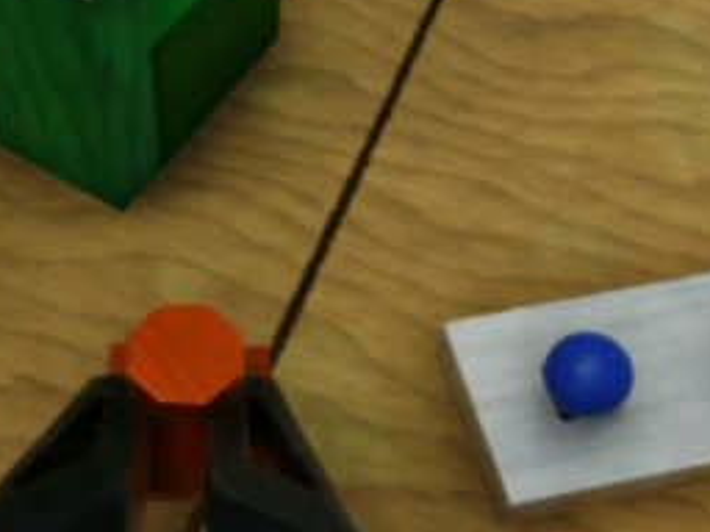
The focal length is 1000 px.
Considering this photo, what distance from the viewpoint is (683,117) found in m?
0.158

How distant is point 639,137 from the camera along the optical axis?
15.5 centimetres

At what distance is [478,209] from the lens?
0.476ft

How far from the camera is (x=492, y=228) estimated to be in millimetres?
143

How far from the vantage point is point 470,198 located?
0.479 feet

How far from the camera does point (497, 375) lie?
12.2cm

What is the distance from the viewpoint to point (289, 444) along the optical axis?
3.15 inches

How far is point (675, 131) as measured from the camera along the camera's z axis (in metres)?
0.157
